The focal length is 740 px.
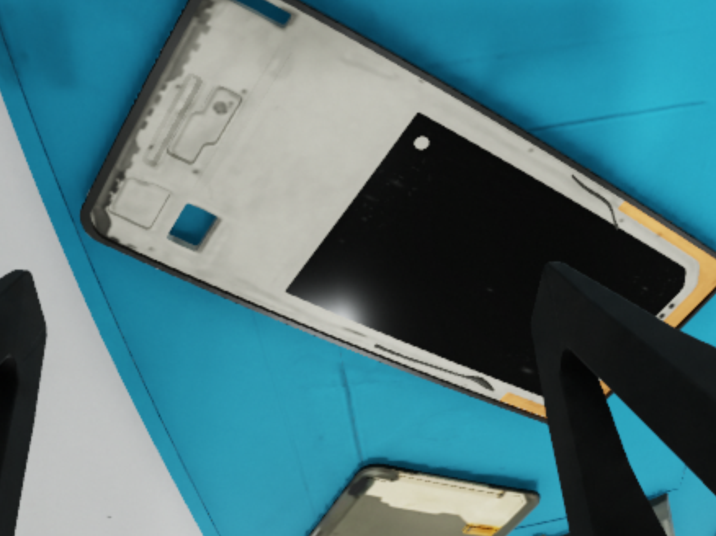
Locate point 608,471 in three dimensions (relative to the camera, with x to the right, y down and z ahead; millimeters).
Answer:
(37, 31, 104)

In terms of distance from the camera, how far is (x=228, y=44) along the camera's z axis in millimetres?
136

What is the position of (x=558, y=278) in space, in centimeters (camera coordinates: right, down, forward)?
(3.1, 0.2, 11.2)

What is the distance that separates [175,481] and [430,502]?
0.272 feet

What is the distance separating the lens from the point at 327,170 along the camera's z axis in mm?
156

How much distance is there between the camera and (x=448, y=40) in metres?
0.143

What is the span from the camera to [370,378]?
204mm

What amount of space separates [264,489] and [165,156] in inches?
5.03

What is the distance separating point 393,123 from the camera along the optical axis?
150mm

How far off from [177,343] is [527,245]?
0.092m

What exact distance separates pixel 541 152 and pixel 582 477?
0.255 ft

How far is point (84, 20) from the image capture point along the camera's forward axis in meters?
0.133

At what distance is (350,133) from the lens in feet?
0.493

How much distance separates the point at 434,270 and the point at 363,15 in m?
0.064

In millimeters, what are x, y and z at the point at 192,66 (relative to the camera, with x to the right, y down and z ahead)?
(-32, -39, 138)

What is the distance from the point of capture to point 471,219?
0.167m

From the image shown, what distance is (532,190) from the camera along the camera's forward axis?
0.163 m

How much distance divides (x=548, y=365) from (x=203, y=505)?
0.158 m
